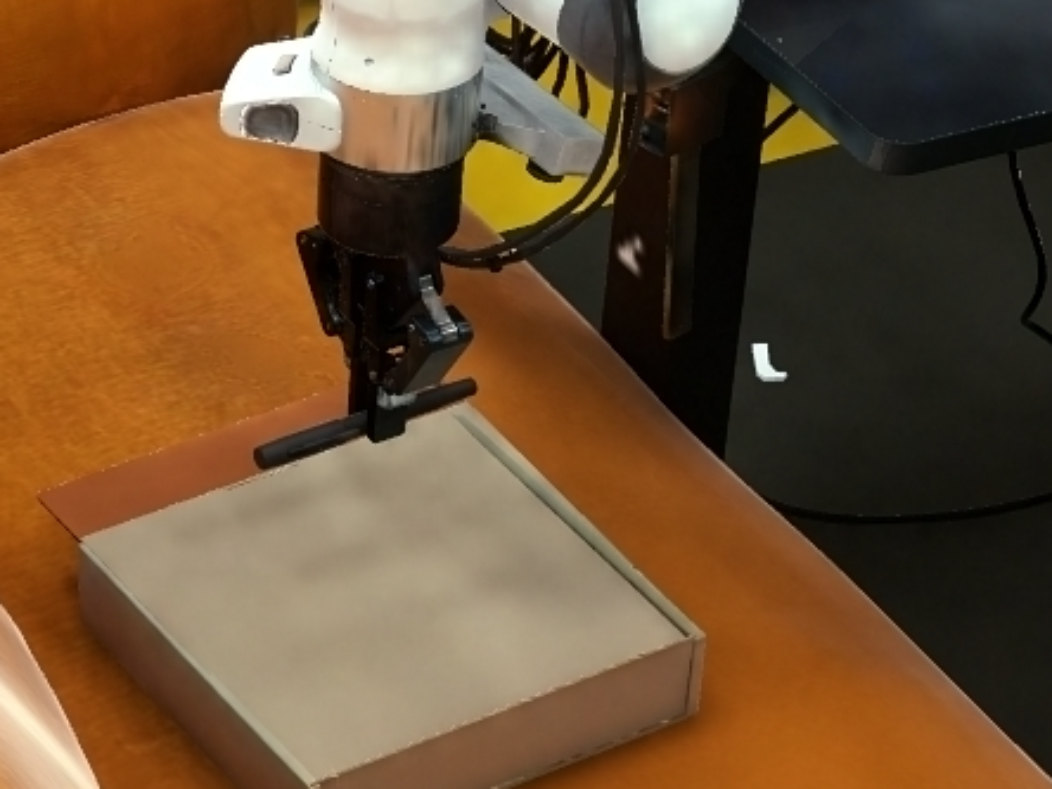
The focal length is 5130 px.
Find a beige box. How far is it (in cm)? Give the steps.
Pixel: (399, 576)
Edge pixels: (145, 690), (585, 518)
Span in the image = √((585 − 145)² + (690 − 518)²) = 472 px
Actual span ≈ 26.0 cm
Depth = focal length × actual span / span in the image = 5130 × 26.0 / 472 = 282.6 cm
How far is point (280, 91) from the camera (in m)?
2.612
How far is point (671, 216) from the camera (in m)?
2.839
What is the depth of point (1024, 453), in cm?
373.3
